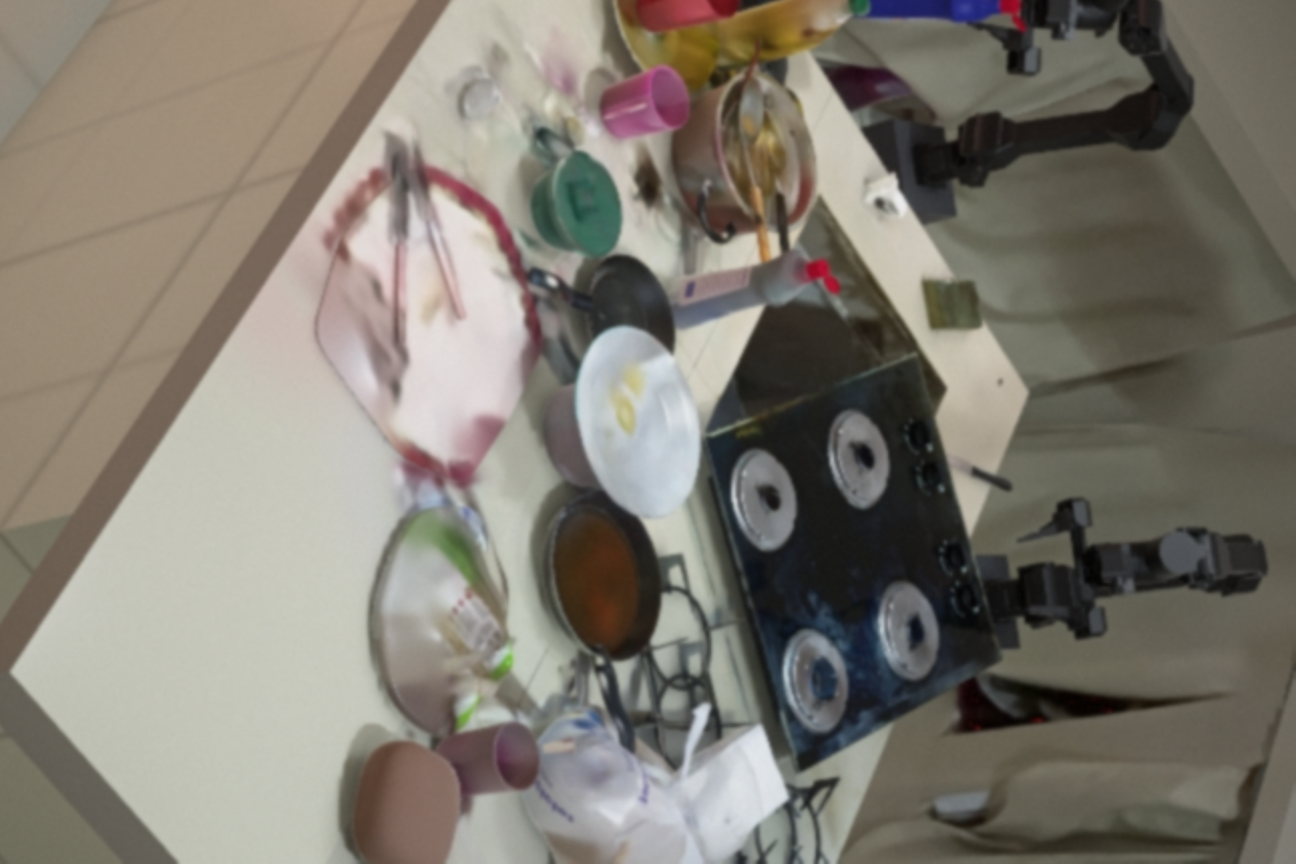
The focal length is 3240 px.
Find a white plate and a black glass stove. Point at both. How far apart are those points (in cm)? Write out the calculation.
White plate: pixel (645, 479), depth: about 406.5 cm
Black glass stove: pixel (860, 521), depth: about 446.9 cm
Offset across the image: about 32.2 cm
Depth offset = 446.9 - 406.5 = 40.4 cm
Total distance = sqrt(offset across the image^2 + depth offset^2) = sqrt(32.2^2 + 40.4^2) = 51.7 cm
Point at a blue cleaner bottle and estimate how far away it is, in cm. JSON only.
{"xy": [977, 9], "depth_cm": 440.0}
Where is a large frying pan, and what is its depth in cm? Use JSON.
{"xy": [615, 613], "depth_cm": 408.2}
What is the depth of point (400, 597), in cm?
376.8
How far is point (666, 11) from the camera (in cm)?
436.0
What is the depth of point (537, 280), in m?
4.06
